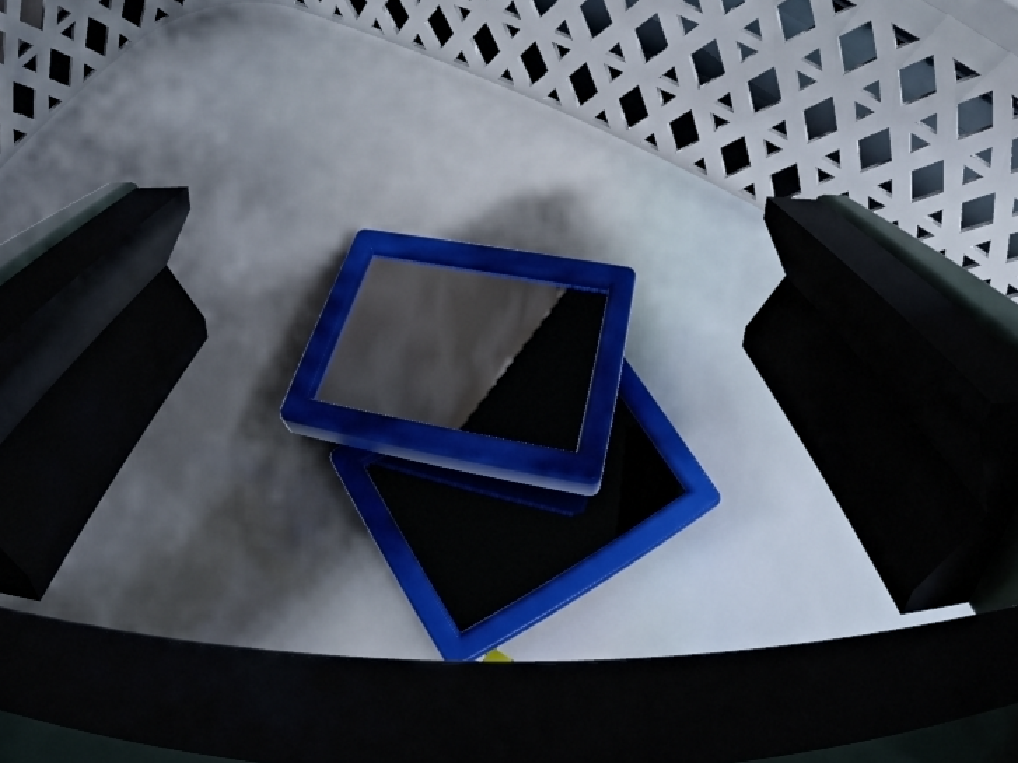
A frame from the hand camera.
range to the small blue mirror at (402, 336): 126 mm
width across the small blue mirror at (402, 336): 52 mm
